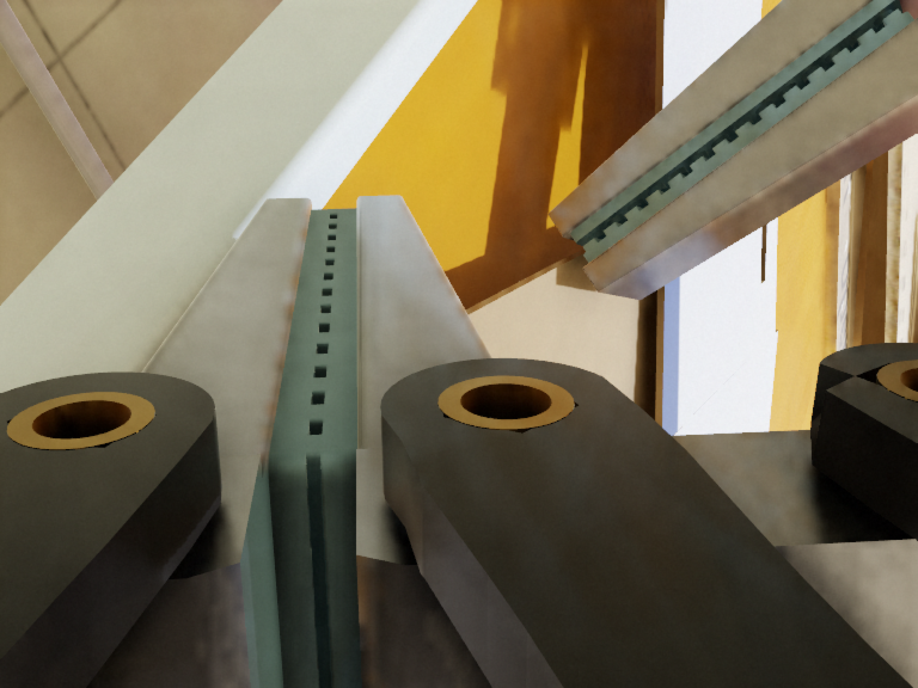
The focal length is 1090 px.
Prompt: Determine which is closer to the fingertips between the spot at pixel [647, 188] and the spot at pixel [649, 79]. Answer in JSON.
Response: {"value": "spot at pixel [647, 188]"}

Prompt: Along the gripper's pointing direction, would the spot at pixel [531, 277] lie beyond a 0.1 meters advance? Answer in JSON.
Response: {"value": false}

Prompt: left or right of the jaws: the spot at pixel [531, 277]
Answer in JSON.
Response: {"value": "right"}

